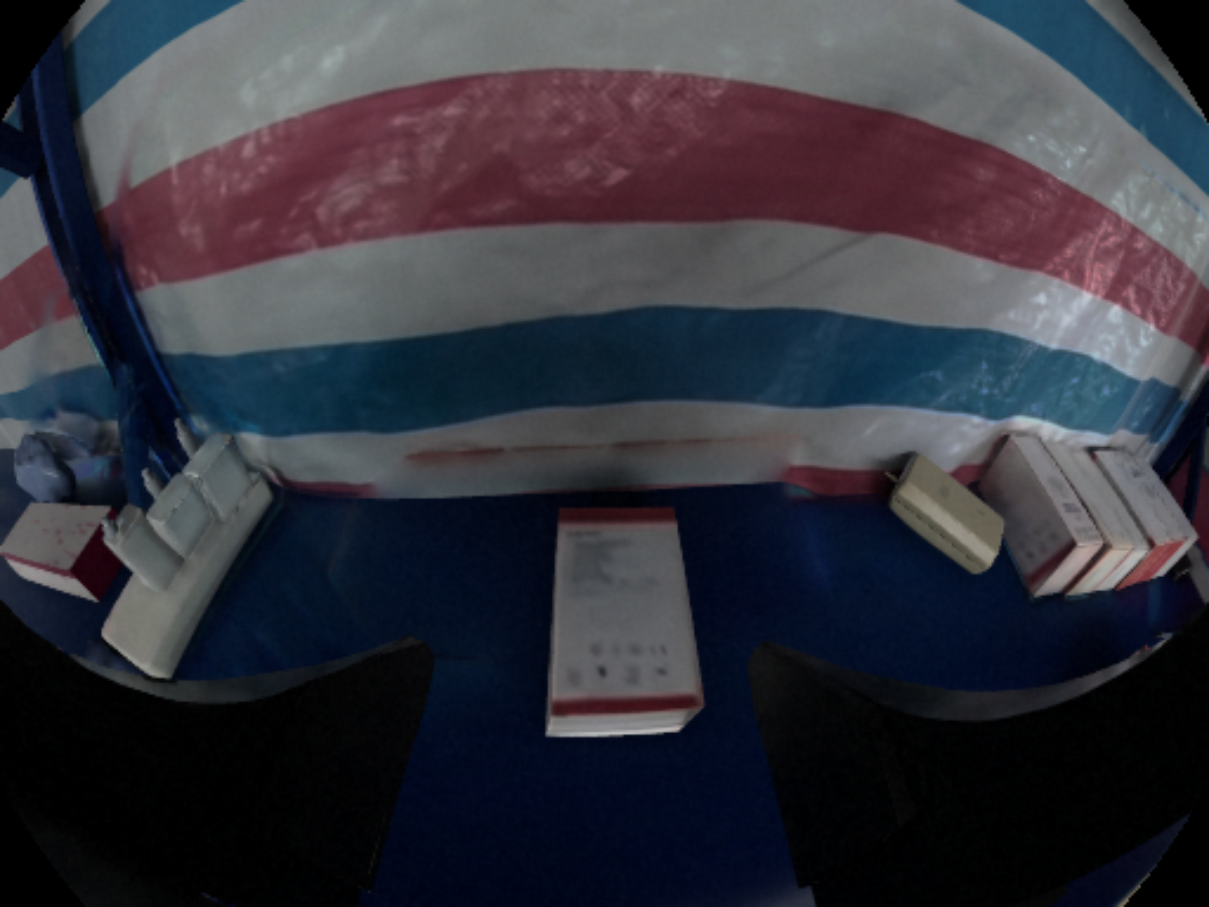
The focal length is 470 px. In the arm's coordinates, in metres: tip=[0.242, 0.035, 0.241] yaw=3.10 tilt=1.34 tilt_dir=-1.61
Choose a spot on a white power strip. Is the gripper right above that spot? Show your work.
White power strip: at (223, 518)
Going straight down, the gripper lands at: (589, 752)
Error right in the picture ≈ -0.281 m
Error up in the picture ≈ 0.116 m
Picture right, in the arm's axes = (cos(yaw), sin(yaw)) = (cos(3.10), sin(3.10)) = (-0.999, 0.042)
Picture up, in the arm's axes = (-sin(yaw), cos(yaw)) = (-0.042, -0.999)
Move = error right × picture right + error up × picture up = -0.281 × (-0.999, 0.042) + 0.116 × (-0.042, -0.999) = (0.276, -0.128) m
New position = tip + move = (0.242, 0.035) + (0.276, -0.128) = (0.518, -0.093) m
Distance to move = √(0.276² + (-0.128)²) = 0.304 m
Lined up (within 0.02 m)? 0.304 ≥ 0.02, so no
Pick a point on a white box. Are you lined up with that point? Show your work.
White box: at (610, 655)
Going straight down, the gripper lands at: (589, 752)
Error right in the picture ≈ 0.009 m
Error up in the picture ≈ 0.039 m
Picture right, in the arm's axes = (cos(yaw), sin(yaw)) = (cos(3.10), sin(3.10)) = (-0.999, 0.042)
Picture up, in the arm's axes = (-sin(yaw), cos(yaw)) = (-0.042, -0.999)
Move = error right × picture right + error up × picture up = 0.009 × (-0.999, 0.042) + 0.039 × (-0.042, -0.999) = (-0.011, -0.039) m
New position = tip + move = (0.242, 0.035) + (-0.011, -0.039) = (0.231, -0.004) m
Distance to move = √((-0.011)² + (-0.039)²) = 0.041 m
Lined up (within 0.02 m)? 0.041 ≥ 0.02, so no
